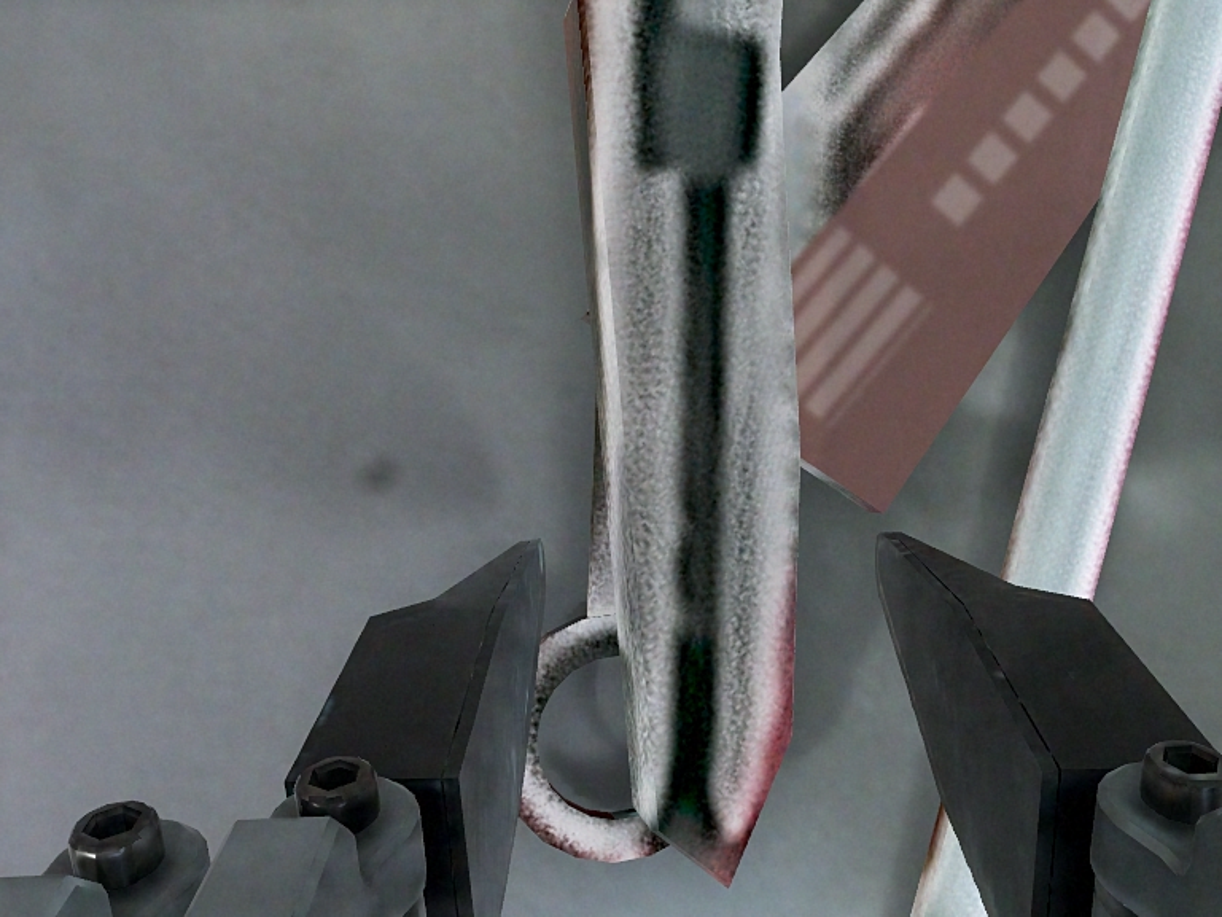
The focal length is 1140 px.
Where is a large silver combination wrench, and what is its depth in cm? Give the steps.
Position in the image: (1062, 500)
Opposite edges: (1077, 282), (1169, 306)
Span in pixels = √((1169 − 1077)² + (306 − 282)²) = 95 px
Physical span ≈ 1.4 cm
Distance from the camera = focal length × physical span ÷ span in pixels = 1140 × 1.4 ÷ 95 = 16.8 cm
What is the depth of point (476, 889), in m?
0.085
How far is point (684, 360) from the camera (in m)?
0.135
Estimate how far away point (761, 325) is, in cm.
13.7
